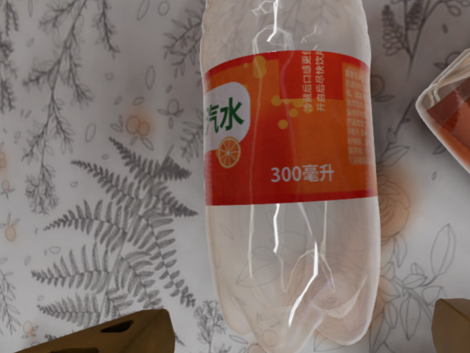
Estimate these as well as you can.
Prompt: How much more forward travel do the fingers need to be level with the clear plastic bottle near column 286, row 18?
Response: ~1.4 inches

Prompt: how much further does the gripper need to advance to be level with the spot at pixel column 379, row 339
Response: ~1.5 inches

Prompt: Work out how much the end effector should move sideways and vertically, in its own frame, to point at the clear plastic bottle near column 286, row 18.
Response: left by 0.2 inches / up by 2.8 inches

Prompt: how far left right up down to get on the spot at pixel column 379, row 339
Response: right by 1.4 inches / down by 2.0 inches

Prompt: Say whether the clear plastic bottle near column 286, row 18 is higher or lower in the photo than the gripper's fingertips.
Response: higher

